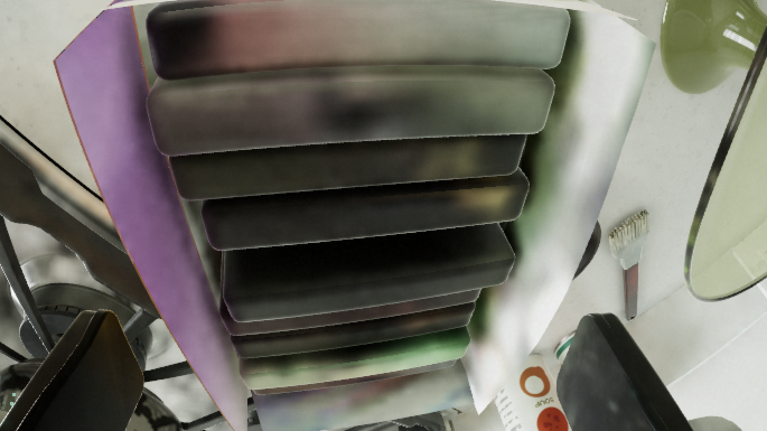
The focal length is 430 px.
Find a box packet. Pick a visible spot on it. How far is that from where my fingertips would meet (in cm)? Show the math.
Where the fingertips would meet: at (347, 319), depth ≈ 8.5 cm
Box packet: at (493, 95), depth ≈ 7.3 cm
Ahead = object depth − fingertip depth = 7.3 − 8.5 = -1.2 cm
Right of the fingertips ≈ 2.6 cm
Down from the fingertips ≈ -4.3 cm
Total distance = √(ahead² + right² + down²) = √((-1.2)² + 2.6² + (-4.3)²) = 5.2 cm
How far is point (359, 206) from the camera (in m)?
0.089
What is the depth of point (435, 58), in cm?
7.0
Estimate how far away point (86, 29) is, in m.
0.047
